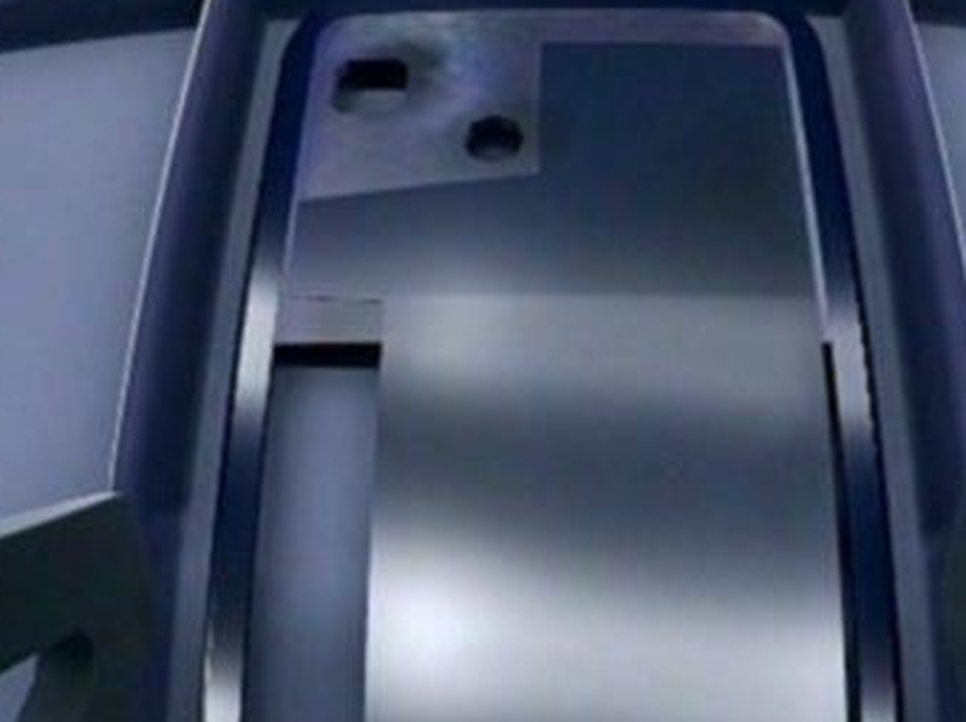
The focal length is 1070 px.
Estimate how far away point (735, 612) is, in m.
0.106
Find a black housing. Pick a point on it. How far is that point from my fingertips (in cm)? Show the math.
Where the fingertips would meet: at (541, 551), depth ~ 9.6 cm
Black housing: at (610, 383), depth ~ 11.3 cm
Ahead = object depth - fingertip depth = 11.3 - 9.6 = 1.7 cm
Right of the fingertips ~ 0.7 cm
Down from the fingertips ~ -1.6 cm
Straight-line distance = sqrt(ahead**2 + right**2 + down**2) = sqrt(1.7**2 + 0.7**2 + (-1.6)**2) = 2.4 cm
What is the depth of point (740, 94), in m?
0.126
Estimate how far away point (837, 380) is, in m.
0.113
